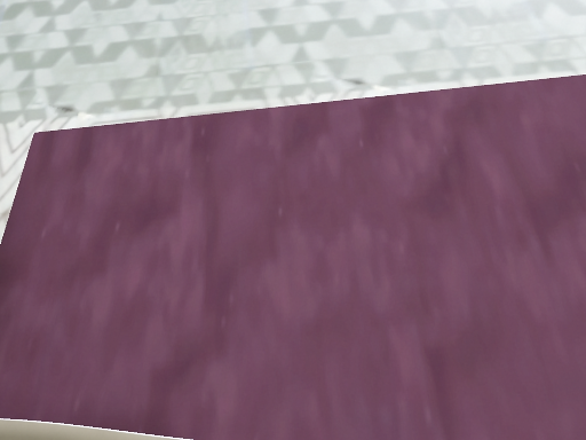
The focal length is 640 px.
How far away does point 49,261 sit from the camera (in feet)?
0.94

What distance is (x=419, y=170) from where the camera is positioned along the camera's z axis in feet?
0.97

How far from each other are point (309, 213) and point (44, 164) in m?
0.14

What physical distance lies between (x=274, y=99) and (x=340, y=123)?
4.0 centimetres

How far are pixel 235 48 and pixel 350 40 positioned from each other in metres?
0.07

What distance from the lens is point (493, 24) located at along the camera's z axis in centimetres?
35.1

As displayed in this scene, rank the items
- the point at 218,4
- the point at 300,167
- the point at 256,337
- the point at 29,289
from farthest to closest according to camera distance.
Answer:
the point at 218,4 > the point at 300,167 > the point at 29,289 > the point at 256,337

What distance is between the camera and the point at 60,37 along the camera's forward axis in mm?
391

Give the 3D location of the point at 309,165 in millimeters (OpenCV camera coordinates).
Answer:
(8, -26, 304)

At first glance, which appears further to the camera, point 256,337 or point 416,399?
point 256,337

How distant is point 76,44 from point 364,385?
0.891 ft

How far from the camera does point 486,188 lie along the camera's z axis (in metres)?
0.28

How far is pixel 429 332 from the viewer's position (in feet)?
0.81

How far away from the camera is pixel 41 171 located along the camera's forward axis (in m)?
0.32

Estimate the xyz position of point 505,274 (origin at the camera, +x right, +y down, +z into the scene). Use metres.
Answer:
(0.085, 0.022, 0.257)

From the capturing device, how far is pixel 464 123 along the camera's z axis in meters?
0.31

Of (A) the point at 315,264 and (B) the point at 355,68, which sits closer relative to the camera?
(A) the point at 315,264

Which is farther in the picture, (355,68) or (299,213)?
(355,68)

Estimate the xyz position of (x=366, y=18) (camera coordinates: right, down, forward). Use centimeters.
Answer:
(4.2, -11.5, 36.7)

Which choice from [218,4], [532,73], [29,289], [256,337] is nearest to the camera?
[256,337]

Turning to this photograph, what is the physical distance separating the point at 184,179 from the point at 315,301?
0.09m

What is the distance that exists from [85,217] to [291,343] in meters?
0.12

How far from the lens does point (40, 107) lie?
35.4 centimetres
